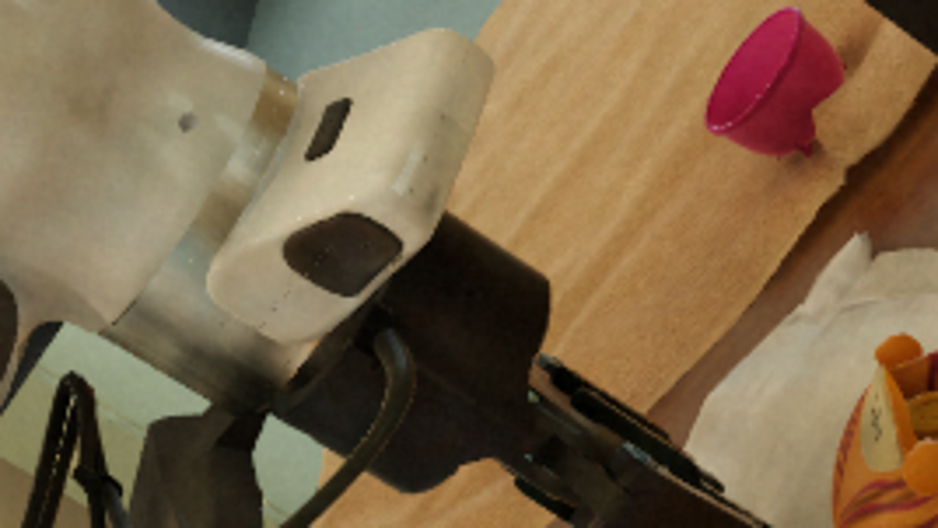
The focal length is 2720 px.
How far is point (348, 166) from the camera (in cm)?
68.9
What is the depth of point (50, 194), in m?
0.695
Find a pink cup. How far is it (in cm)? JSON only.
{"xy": [792, 75], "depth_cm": 105.2}
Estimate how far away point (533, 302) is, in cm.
75.7
